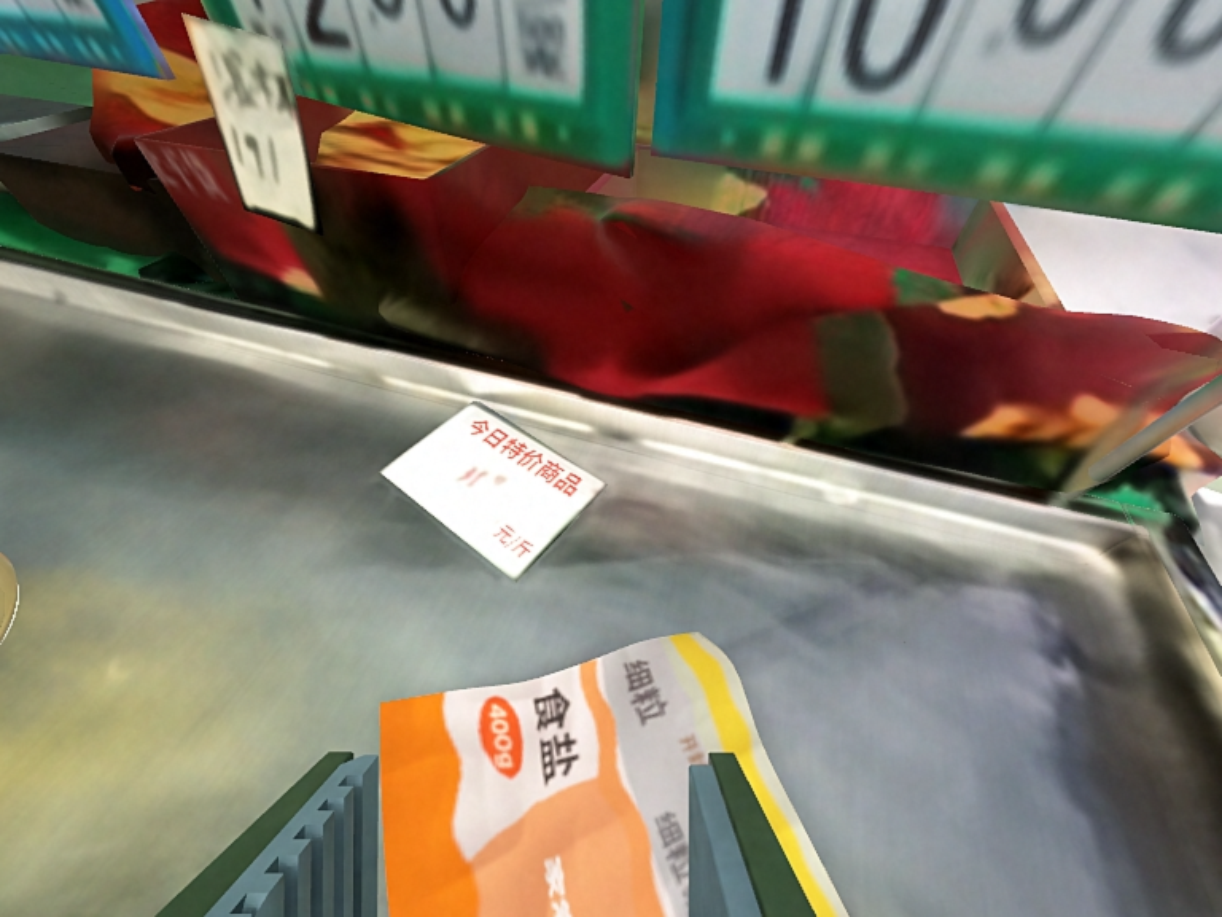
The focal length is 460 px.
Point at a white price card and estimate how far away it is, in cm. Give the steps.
Location: (516, 502)
Edge pixels: (451, 530), (529, 434)
Apparent size = sqrt((529 - 451)^2 + (530 - 434)^2) = 124 px
Actual size: about 9.3 cm
Depth = focal length * actual size / apparent size = 460 * 9.3 / 124 = 34.5 cm
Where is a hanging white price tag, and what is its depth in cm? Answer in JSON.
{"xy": [287, 180], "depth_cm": 25.6}
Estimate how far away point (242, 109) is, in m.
0.241
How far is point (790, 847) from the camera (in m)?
0.180
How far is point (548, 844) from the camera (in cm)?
18.6
